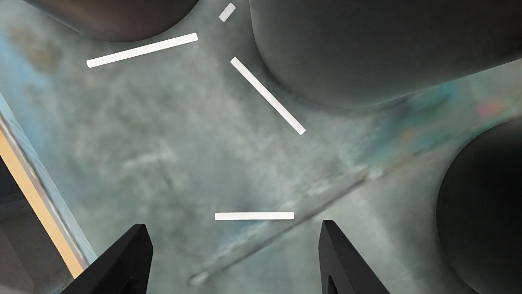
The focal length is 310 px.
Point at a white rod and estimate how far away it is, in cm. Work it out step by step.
Position in the image: (287, 216)
Opposite edges: (215, 216), (293, 215)
Apparent size = √((293 − 215)² + (216 − 215)²) = 78 px
Real size ≈ 3.9 cm
Distance from the camera = focal length × real size ÷ apparent size = 310 × 3.9 ÷ 78 = 15.5 cm
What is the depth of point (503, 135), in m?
0.135
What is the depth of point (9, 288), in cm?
59.6
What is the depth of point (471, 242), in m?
0.128
